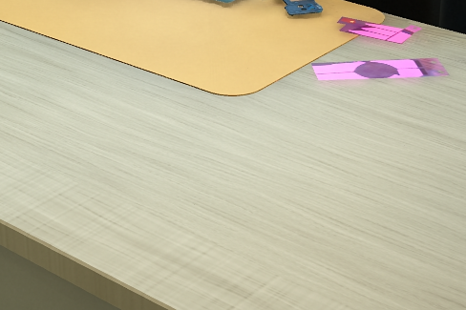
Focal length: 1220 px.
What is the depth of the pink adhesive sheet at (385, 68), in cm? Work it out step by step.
Physical size ≈ 13.5 cm
Edge pixels: (314, 71), (443, 67)
Apparent size = √((443 − 314)² + (71 − 67)²) = 129 px
Distance = focal length × physical size ÷ apparent size = 1220 × 13.5 ÷ 129 = 127.7 cm
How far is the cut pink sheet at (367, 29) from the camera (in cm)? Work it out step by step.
Physical size ≈ 7.7 cm
Edge pixels: (343, 26), (412, 35)
Apparent size = √((412 − 343)² + (35 − 26)²) = 70 px
Distance = focal length × physical size ÷ apparent size = 1220 × 7.7 ÷ 70 = 134.2 cm
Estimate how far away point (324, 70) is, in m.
1.282
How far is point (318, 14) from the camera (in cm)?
142.7
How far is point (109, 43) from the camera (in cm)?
137.4
